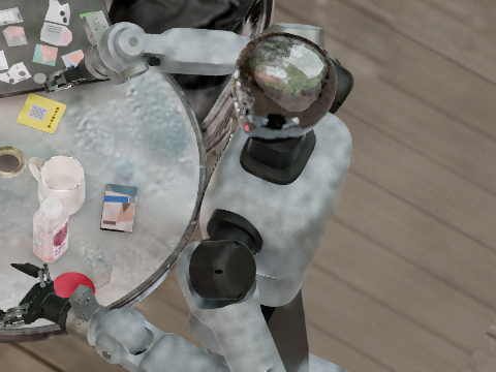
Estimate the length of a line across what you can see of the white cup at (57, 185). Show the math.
Actual size ≈ 9.2 cm
Endpoints: (38, 187), (84, 183)
Size in pixels = √((84 − 38)² + (187 − 183)²) = 46 px
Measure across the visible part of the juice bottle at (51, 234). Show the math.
Actual size ≈ 6.9 cm
Endpoints: (33, 234), (67, 234)
Size in pixels = 67 − 33 = 34 px
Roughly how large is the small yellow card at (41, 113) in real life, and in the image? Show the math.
Actual size ≈ 8.1 cm
Endpoints: (22, 107), (59, 119)
Size in pixels = √((59 − 22)² + (119 − 107)²) = 39 px
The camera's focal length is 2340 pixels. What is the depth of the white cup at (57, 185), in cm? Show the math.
Distance from the camera = focal length × actual size / size in pixels = 2340 × 9.2 / 46 = 468.0 cm
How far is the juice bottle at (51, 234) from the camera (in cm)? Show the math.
Distance from the camera = focal length × actual size / size in pixels = 2340 × 6.9 / 34 = 474.9 cm
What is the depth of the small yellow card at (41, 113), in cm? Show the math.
Distance from the camera = focal length × actual size / size in pixels = 2340 × 8.1 / 39 = 486.0 cm
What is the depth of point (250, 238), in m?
3.988
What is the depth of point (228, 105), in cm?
486.5
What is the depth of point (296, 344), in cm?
456.2
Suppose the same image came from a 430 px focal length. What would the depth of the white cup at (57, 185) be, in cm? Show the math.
Distance from the camera = focal length × actual size / size in pixels = 430 × 9.2 / 46 = 86.0 cm
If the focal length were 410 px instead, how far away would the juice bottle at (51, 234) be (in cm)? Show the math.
Distance from the camera = focal length × actual size / size in pixels = 410 × 6.9 / 34 = 83.2 cm
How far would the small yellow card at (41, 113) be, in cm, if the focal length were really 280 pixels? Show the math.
Distance from the camera = focal length × actual size / size in pixels = 280 × 8.1 / 39 = 58.2 cm
